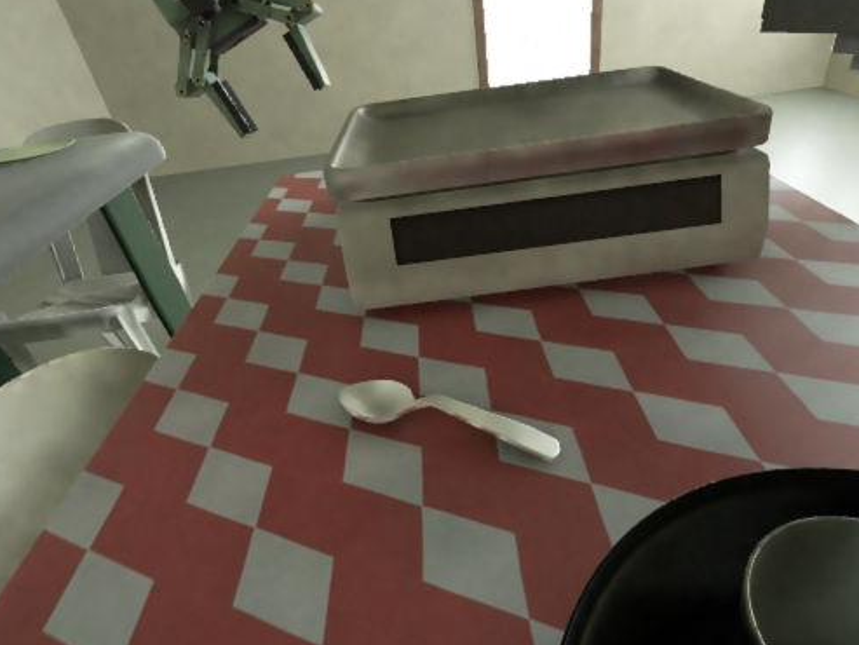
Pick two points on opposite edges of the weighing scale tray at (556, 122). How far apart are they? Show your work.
True size ≈ 34.2 cm
Opposite edges: (327, 156), (752, 99)
Size in pixels = sqrt((752 - 327)^2 + (156 - 99)^2) = 429 px
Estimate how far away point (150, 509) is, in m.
0.29
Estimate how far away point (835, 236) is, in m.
0.45
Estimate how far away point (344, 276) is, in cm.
49.9
